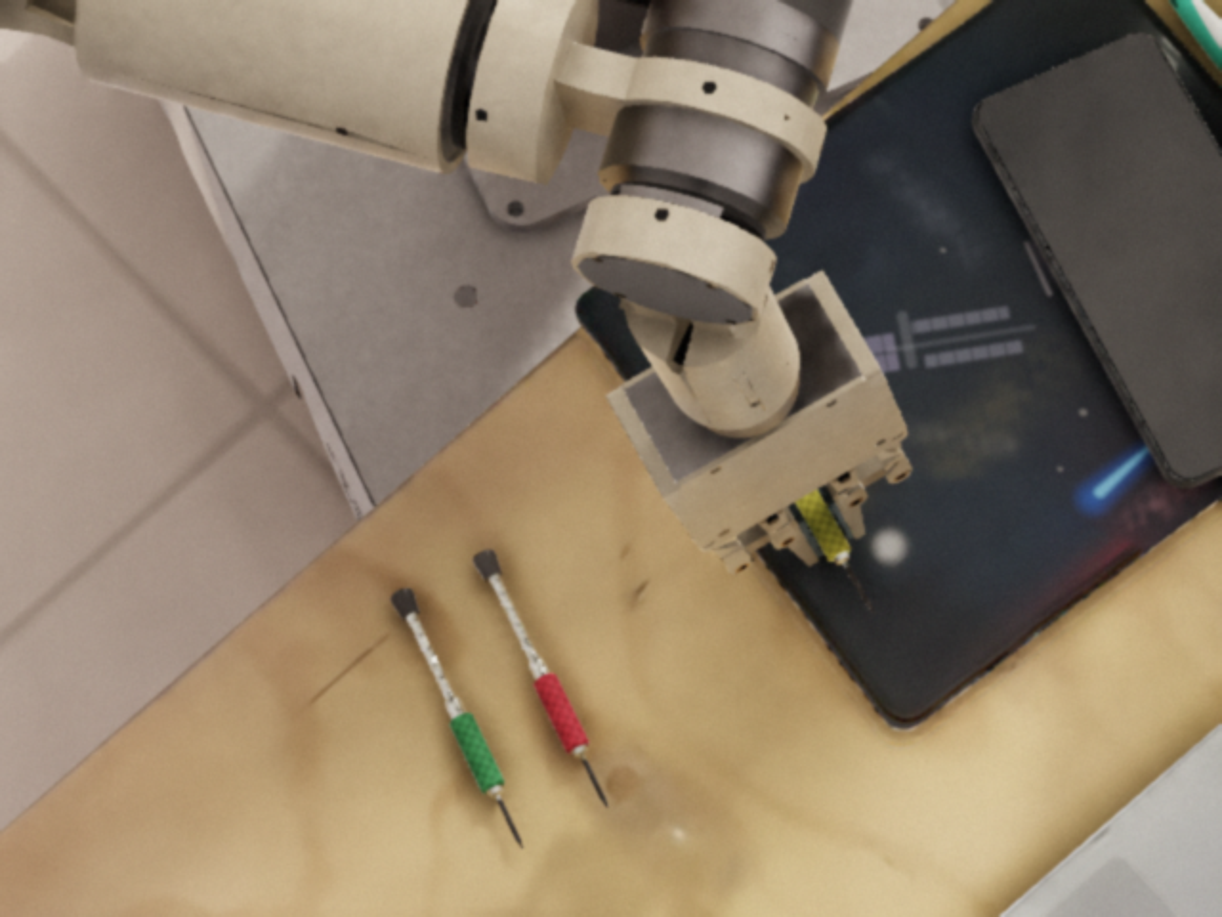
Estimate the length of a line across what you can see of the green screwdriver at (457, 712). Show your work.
Actual span ≈ 10.8 cm
Edges: (399, 589), (522, 847)
Span in pixels = √((522 − 399)² + (847 − 589)²) = 286 px
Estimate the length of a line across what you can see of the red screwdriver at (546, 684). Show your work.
Actual span ≈ 10.8 cm
Edges: (480, 552), (608, 807)
Span in pixels = √((608 − 480)² + (807 − 552)²) = 285 px
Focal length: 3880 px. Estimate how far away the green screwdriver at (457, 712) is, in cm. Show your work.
Depth = focal length × actual span / span in pixels = 3880 × 10.8 / 286 = 146.5 cm
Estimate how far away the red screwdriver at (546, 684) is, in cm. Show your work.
Depth = focal length × actual span / span in pixels = 3880 × 10.8 / 285 = 147.0 cm
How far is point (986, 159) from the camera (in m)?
1.502
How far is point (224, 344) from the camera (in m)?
2.300
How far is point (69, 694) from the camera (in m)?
2.231
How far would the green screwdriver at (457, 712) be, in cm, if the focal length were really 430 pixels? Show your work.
Depth = focal length × actual span / span in pixels = 430 × 10.8 / 286 = 16.2 cm
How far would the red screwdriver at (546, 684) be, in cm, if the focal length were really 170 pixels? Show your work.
Depth = focal length × actual span / span in pixels = 170 × 10.8 / 285 = 6.4 cm
